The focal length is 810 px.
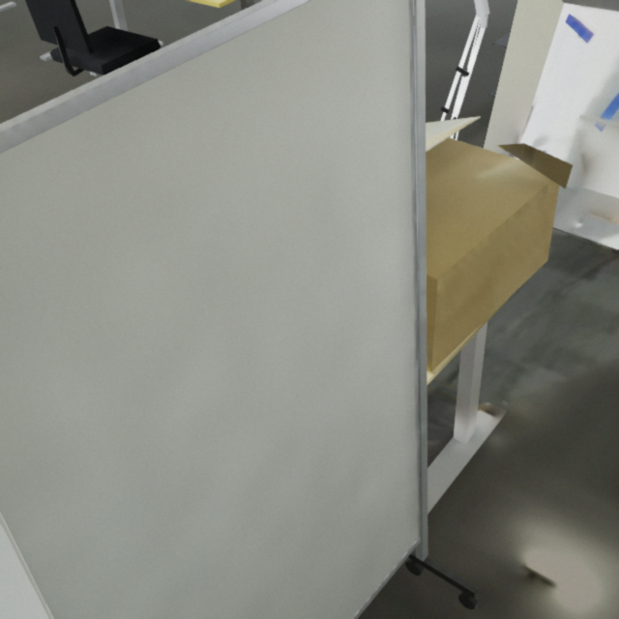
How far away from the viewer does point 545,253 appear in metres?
2.54

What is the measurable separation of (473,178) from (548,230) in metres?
0.31

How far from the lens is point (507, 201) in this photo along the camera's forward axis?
7.464 feet

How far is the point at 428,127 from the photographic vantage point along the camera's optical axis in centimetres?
255.9

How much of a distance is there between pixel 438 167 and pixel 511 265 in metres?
0.37

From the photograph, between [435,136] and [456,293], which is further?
[435,136]

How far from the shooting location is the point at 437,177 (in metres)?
2.40

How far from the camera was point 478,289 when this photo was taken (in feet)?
7.37

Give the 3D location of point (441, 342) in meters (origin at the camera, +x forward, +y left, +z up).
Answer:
(2.195, -0.359, -0.091)

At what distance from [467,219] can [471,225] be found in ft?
0.11

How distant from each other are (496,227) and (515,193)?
0.19 m

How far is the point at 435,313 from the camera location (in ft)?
6.86

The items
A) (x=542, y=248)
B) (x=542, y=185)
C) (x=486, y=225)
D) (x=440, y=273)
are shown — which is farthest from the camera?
(x=542, y=248)

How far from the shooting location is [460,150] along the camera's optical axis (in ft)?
8.26

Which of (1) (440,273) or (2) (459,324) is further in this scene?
(2) (459,324)

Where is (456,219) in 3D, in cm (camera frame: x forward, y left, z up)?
(222.3, -40.3, 24.9)

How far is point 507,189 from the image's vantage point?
7.632ft

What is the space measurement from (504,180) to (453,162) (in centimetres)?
17.8

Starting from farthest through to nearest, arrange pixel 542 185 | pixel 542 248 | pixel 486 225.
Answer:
pixel 542 248 → pixel 542 185 → pixel 486 225

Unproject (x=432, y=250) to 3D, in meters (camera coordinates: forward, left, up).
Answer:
(2.114, -0.323, 0.153)

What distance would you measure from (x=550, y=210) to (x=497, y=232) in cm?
33.3

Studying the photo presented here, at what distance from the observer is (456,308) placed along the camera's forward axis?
217.7cm

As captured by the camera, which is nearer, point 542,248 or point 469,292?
point 469,292
